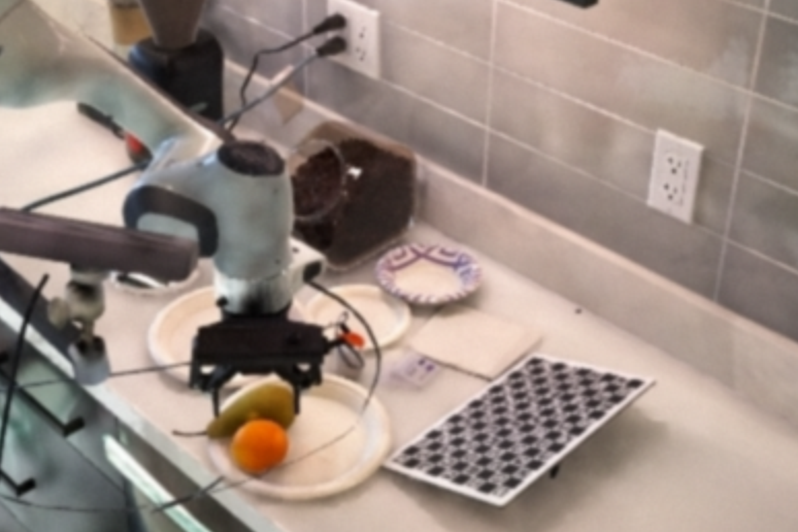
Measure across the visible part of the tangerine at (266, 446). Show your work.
Physical span ≈ 6.7 cm
Opposite edges: (230, 446), (288, 446)
Span in the image = 288 - 230 = 58 px
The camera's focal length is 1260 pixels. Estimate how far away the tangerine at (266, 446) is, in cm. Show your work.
Depth = focal length * physical span / span in the image = 1260 * 6.7 / 58 = 145.6 cm
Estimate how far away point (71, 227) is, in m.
0.996
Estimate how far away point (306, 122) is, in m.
2.120
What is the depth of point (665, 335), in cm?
169.2
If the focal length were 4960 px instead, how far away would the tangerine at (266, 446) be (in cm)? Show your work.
Depth = focal length * physical span / span in the image = 4960 * 6.7 / 58 = 573.0 cm
